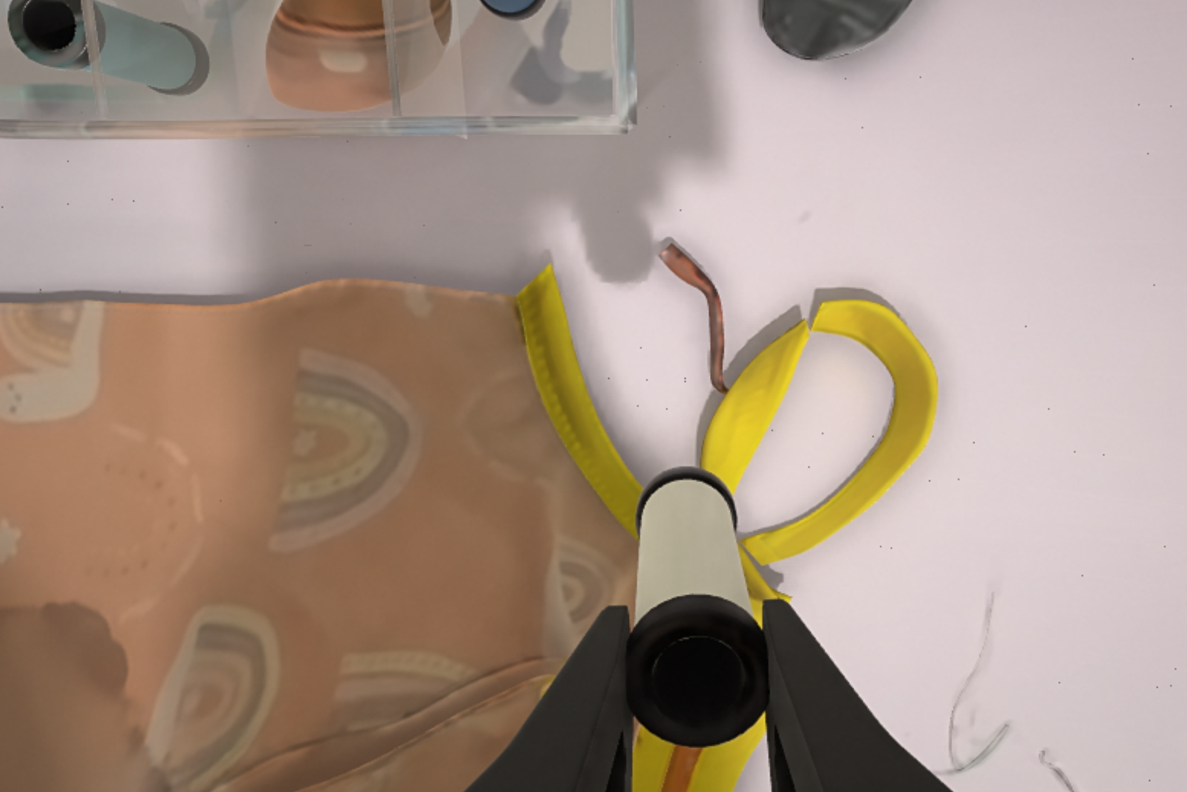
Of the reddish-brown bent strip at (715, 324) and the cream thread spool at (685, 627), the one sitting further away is the reddish-brown bent strip.
